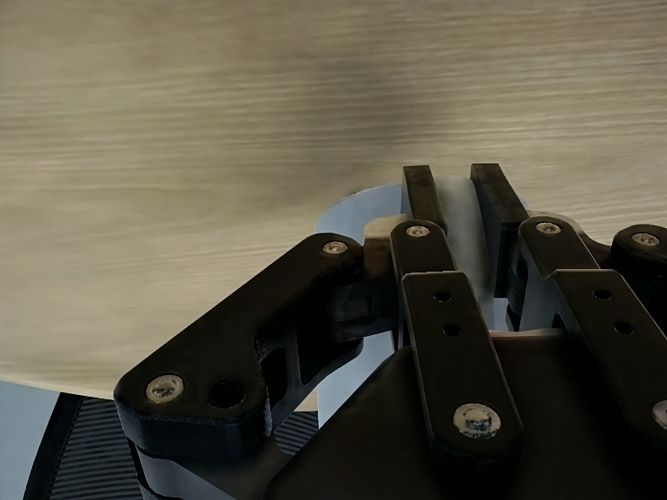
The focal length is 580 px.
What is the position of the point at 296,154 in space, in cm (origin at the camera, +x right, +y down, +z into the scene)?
(-2.0, -5.3, 32.0)

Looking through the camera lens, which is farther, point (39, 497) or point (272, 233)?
point (39, 497)

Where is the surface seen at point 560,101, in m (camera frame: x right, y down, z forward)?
(0.115, -0.075, 0.292)

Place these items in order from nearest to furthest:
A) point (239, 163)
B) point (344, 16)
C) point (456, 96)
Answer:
point (344, 16) < point (456, 96) < point (239, 163)

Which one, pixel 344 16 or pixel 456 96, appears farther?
pixel 456 96

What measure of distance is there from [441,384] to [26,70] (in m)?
0.266

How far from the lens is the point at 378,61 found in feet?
0.881

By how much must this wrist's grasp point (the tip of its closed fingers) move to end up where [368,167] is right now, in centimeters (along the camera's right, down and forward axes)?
(-1.3, -3.1, 16.0)

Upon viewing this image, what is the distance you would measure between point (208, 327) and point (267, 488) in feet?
0.104

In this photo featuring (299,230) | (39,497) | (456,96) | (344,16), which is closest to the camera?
(344,16)

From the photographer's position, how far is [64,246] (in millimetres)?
389

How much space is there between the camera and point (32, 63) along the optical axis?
0.266 m

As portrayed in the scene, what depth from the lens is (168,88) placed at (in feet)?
0.917

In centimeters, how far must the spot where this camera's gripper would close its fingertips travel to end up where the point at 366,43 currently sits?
12.1

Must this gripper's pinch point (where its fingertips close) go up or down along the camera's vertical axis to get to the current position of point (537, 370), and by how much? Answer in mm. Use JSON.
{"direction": "down", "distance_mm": 35}

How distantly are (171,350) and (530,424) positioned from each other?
0.056 m

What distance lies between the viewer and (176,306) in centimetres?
46.3

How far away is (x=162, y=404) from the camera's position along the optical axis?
8.5 centimetres

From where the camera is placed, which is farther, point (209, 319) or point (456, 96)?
point (456, 96)

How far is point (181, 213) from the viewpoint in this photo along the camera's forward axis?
1.187 feet

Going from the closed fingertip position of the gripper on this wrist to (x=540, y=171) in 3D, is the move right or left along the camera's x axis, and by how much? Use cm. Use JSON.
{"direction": "right", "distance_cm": 8.7}

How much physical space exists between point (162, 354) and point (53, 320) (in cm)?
43.7

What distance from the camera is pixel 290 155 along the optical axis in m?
0.320

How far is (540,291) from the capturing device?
4.37 inches

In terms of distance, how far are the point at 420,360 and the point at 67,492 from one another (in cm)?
77.0

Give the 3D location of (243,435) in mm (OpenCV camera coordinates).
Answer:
(-13, 27, 83)
